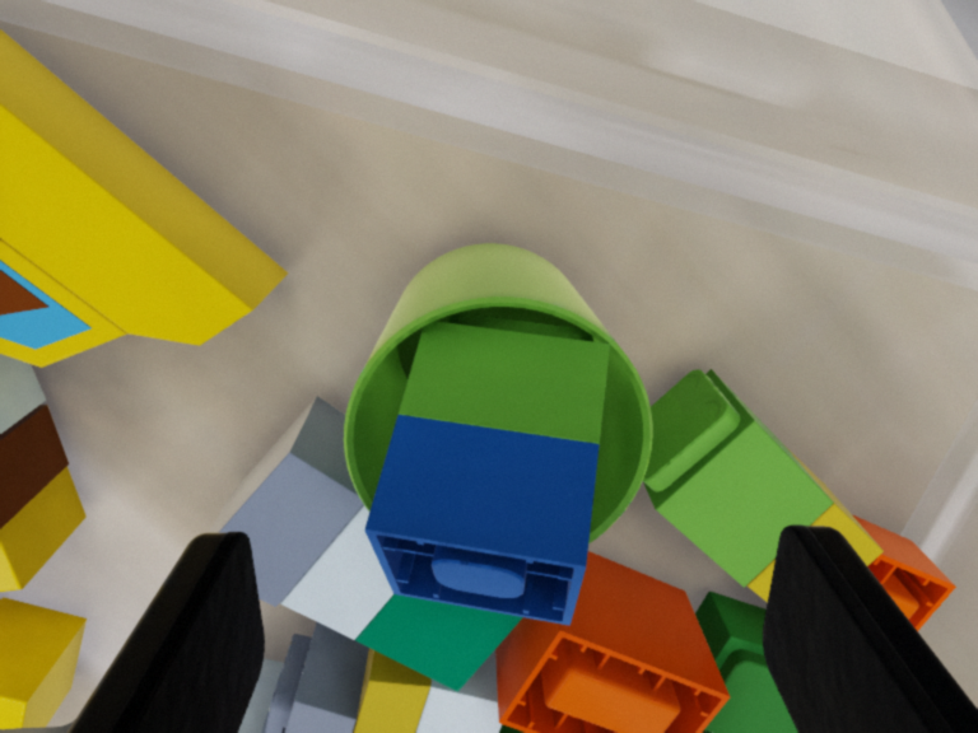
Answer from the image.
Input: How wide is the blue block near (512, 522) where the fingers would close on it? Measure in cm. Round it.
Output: about 3 cm
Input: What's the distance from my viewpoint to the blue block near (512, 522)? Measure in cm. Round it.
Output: about 10 cm
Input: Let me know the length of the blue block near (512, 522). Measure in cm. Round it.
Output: about 5 cm
